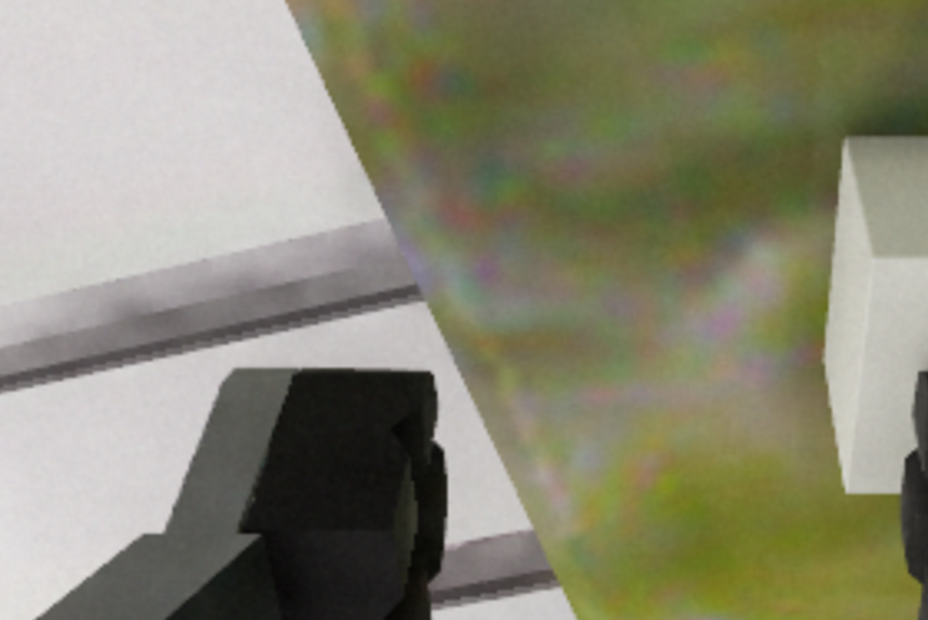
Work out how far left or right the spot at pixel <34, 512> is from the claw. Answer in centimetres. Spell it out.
six centimetres left

